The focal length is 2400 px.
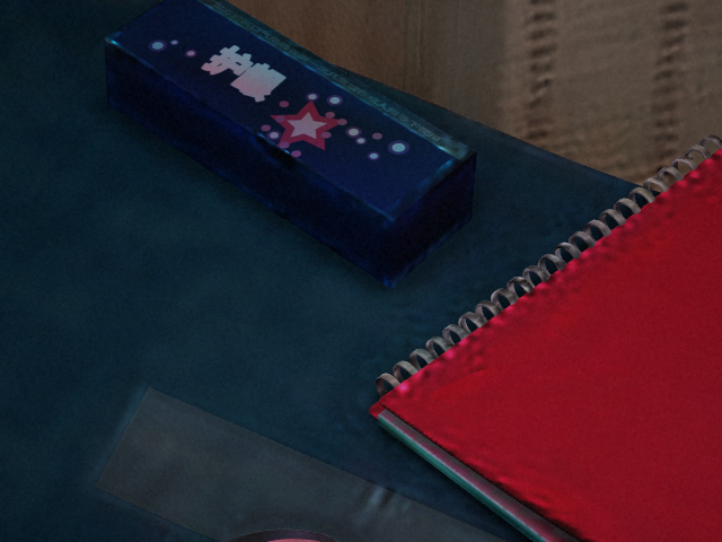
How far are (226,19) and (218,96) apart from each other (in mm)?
52

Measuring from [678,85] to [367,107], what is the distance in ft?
0.84

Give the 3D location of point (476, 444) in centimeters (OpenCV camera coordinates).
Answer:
(4.3, 6.4, 88.3)

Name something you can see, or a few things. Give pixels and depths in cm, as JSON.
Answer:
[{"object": "dark blue box", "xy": [378, 198], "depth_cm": 95.1}]

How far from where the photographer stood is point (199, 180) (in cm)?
101.8

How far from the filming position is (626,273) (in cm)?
95.0

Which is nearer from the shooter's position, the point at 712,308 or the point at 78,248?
the point at 712,308

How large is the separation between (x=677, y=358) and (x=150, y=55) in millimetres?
268

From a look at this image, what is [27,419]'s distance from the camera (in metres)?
0.92

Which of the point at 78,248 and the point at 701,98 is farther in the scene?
the point at 701,98

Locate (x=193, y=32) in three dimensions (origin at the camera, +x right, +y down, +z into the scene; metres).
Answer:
(-0.072, -0.102, 1.031)

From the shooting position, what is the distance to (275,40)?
102.6 cm

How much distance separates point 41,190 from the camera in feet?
3.33

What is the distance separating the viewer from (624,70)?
1176mm

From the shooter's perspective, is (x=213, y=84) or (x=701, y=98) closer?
(x=213, y=84)

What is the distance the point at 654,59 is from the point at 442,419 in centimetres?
34.4

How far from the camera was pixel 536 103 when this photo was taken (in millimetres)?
1175

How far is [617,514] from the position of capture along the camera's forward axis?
849 millimetres
